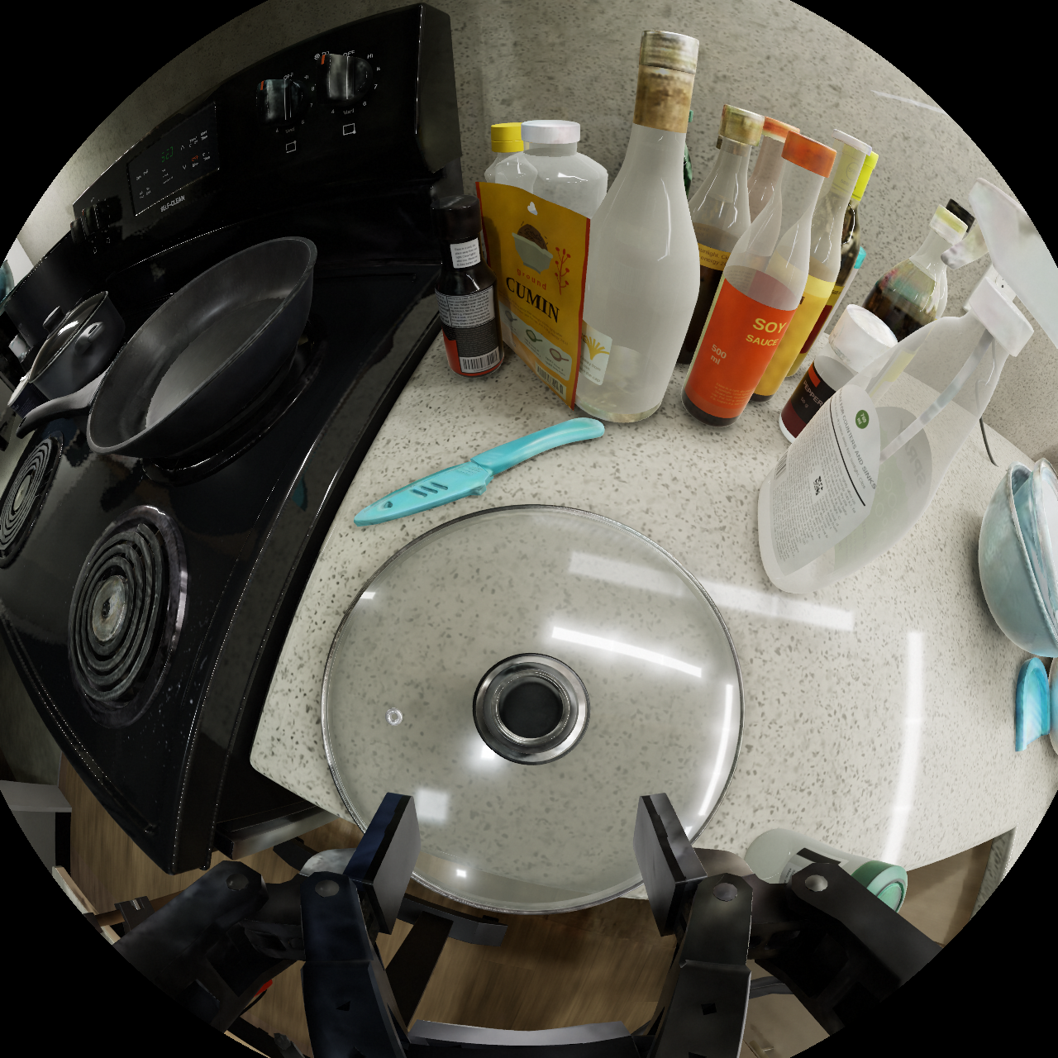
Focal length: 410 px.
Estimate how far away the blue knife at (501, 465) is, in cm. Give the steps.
Actual size: about 20.0 cm
Edges: (357, 526), (601, 423)
Size in pixels = sqrt((601 - 357)^2 + (526 - 423)^2) = 265 px
Distance = focal length * actual size / size in pixels = 410 * 20.0 / 265 = 30.9 cm
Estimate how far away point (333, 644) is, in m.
0.233
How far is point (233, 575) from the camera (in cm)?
20.7
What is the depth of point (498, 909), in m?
0.161
